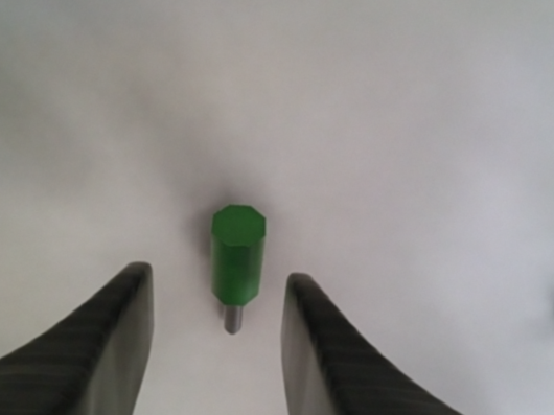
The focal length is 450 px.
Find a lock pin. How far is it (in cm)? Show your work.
Location: (241, 222)
Edge pixels: (211, 269), (261, 269)
Apparent size = 261 − 211 = 50 px
True size ≈ 1.4 cm
Depth = focal length × true size / apparent size = 450 × 1.4 / 50 = 12.6 cm
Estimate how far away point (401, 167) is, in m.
0.118
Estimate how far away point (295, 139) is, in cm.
11.5
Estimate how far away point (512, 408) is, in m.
0.178
